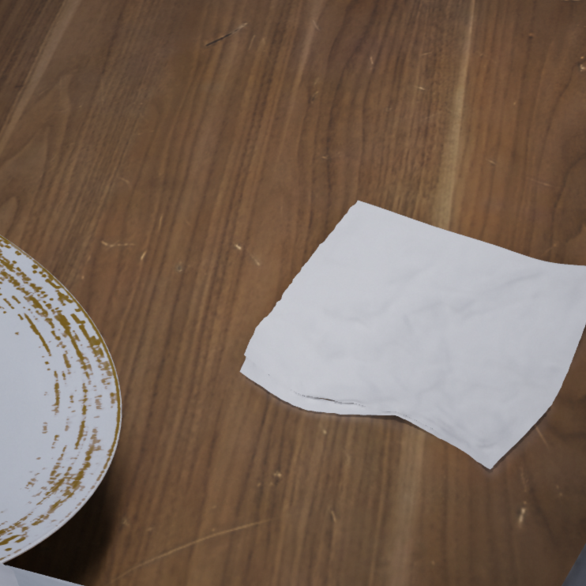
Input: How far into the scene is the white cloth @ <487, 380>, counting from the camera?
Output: About 25.8 inches
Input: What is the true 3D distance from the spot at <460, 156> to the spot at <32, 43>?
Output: About 12.6 inches
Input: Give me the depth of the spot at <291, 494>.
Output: About 24.3 inches
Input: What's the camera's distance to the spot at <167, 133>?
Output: About 32.9 inches
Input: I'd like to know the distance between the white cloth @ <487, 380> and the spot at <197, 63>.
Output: About 13.6 inches
